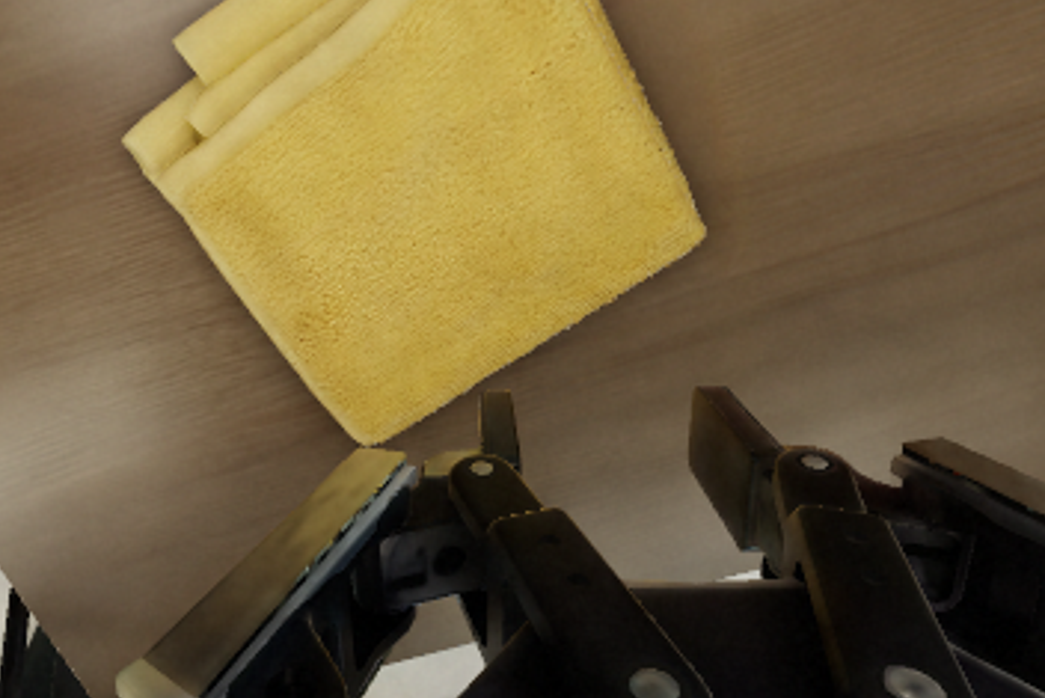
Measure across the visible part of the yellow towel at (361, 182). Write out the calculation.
Actual size ~ 18.8 cm
Edges: (227, 281), (602, 8)
Size in pixels = sqrt((602 - 227)**2 + (281 - 8)**2) = 464 px
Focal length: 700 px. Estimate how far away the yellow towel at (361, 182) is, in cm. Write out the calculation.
Depth = focal length * actual size / size in pixels = 700 * 18.8 / 464 = 28.4 cm
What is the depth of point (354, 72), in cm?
26.5
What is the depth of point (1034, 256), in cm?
30.7
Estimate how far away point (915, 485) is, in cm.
11.4
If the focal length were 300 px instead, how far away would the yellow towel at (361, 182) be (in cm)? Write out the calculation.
Depth = focal length * actual size / size in pixels = 300 * 18.8 / 464 = 12.2 cm
